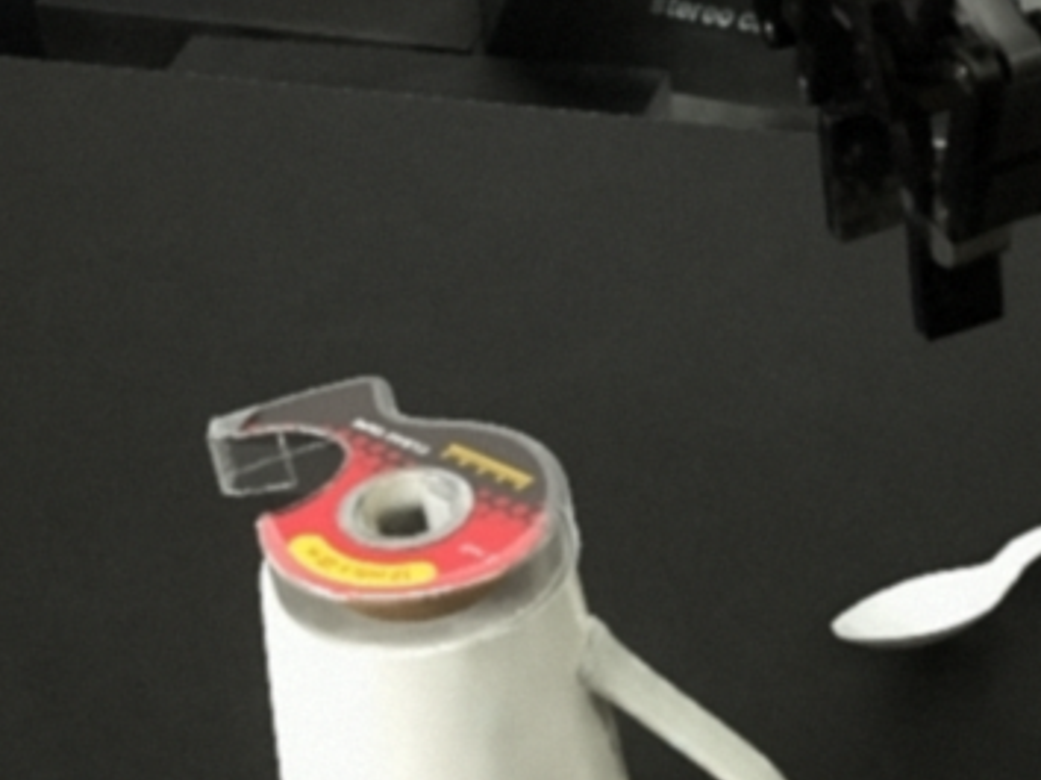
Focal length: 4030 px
| the clear tape dispenser @ column 424, row 563 aperture needed (inches) | 2.7 |
| more distant: the clear tape dispenser @ column 424, row 563 or the white spoon @ column 945, row 607 | white spoon |
